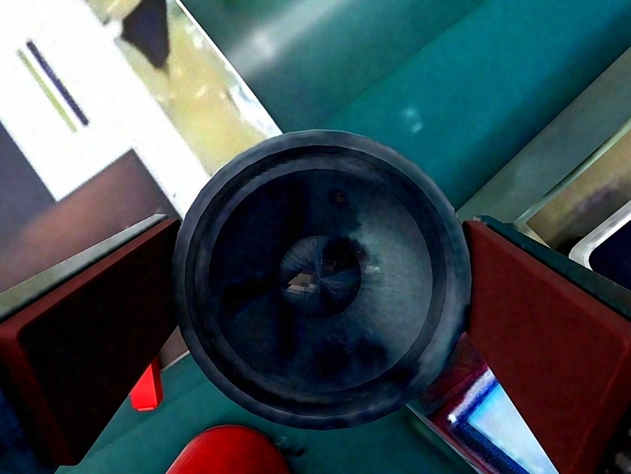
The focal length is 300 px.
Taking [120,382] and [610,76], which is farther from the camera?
[610,76]

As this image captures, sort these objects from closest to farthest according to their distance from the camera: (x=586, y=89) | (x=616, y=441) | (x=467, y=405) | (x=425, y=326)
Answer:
(x=616, y=441)
(x=425, y=326)
(x=467, y=405)
(x=586, y=89)

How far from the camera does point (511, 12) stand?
0.181 metres

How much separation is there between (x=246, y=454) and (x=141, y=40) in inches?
9.14

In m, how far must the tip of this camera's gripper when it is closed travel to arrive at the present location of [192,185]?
0.115

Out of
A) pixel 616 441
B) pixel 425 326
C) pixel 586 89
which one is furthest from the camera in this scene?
pixel 586 89

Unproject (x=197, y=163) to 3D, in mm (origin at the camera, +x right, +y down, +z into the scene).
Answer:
(-63, -40, 162)

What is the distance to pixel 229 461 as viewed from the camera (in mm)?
157

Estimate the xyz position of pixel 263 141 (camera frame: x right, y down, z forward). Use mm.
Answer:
(-11, -21, 66)

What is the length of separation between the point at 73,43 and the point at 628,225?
30.1 centimetres

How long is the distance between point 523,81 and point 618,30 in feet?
0.201

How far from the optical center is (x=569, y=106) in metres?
0.176

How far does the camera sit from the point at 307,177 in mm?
68

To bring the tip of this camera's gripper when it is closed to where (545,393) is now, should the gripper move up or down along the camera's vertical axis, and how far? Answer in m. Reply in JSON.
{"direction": "down", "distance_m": 0.016}

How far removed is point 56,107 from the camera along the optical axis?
6.56 inches

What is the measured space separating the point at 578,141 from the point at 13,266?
11.38 inches

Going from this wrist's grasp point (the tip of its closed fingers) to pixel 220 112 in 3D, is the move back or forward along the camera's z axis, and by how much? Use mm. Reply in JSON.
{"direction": "forward", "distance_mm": 86}

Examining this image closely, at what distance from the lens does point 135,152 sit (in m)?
0.164

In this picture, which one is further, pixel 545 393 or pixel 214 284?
pixel 214 284

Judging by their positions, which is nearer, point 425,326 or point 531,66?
point 425,326

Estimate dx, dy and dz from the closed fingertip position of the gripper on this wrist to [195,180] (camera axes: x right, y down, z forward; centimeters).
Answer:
(-6.6, -3.7, 8.7)

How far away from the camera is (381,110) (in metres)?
0.185

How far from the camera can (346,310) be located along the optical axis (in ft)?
0.242

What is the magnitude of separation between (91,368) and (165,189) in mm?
136

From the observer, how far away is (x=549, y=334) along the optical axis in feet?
0.141

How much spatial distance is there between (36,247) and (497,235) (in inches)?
8.64

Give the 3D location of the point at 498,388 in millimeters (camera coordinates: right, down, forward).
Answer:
(89, 73, 147)
